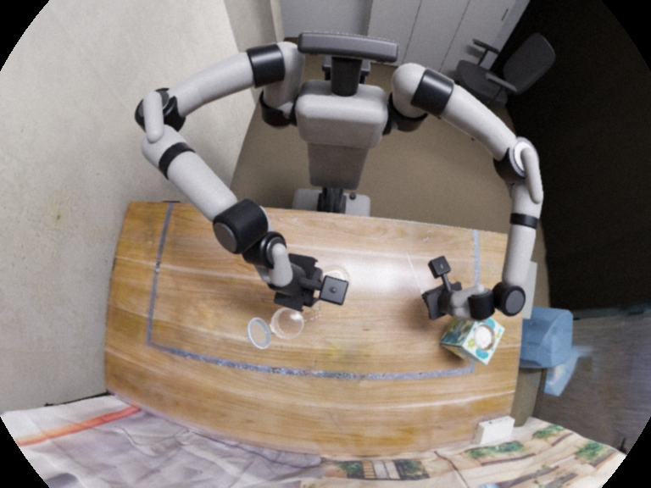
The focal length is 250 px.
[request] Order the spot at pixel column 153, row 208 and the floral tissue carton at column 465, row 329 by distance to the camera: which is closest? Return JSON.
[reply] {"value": "floral tissue carton at column 465, row 329"}
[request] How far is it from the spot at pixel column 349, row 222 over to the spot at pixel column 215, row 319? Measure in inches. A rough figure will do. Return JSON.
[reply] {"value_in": 19}
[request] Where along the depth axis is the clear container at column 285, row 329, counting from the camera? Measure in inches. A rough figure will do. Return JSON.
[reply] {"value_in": 26}
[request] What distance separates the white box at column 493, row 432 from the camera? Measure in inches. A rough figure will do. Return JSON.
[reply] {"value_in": 21}
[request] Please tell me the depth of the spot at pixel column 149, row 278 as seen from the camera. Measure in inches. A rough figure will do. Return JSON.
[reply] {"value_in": 27}
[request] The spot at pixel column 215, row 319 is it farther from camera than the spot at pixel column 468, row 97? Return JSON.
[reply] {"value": true}
